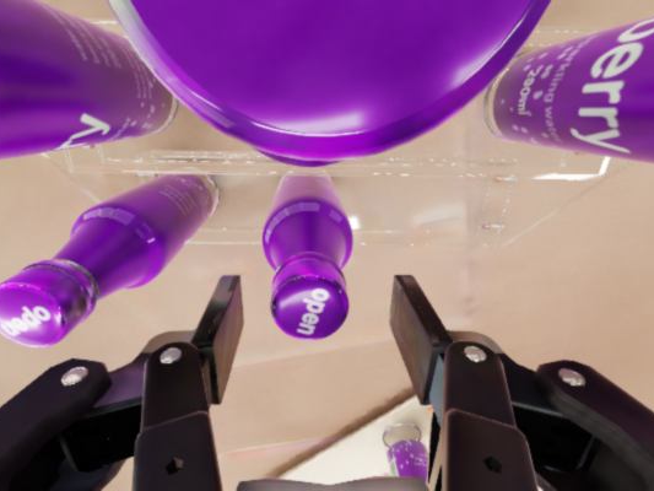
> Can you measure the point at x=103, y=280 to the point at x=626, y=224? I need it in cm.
42.4 centimeters.
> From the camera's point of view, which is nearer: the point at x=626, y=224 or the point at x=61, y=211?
The point at x=61, y=211.
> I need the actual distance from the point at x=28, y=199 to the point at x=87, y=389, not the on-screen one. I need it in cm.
31.5 centimeters.
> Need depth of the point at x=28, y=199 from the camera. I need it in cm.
27.3 centimeters.
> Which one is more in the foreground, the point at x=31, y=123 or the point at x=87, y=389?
The point at x=87, y=389.
